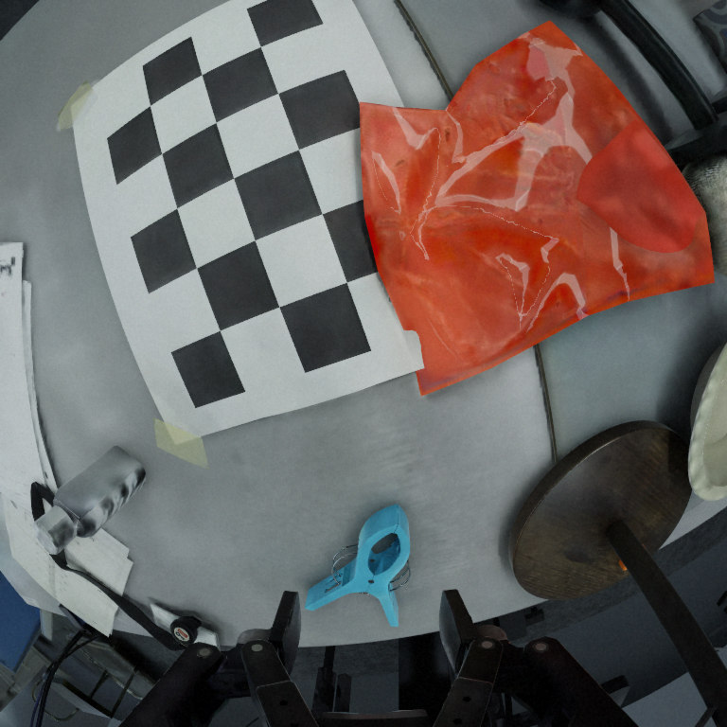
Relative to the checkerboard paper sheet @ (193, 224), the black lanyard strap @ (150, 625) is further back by 10 centimetres.
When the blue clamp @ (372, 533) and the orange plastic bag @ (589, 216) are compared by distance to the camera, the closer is the orange plastic bag.
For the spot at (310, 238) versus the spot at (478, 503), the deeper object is the spot at (478, 503).
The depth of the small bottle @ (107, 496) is 19 centimetres.
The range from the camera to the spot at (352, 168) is 17 centimetres.
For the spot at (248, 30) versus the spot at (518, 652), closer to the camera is the spot at (518, 652).
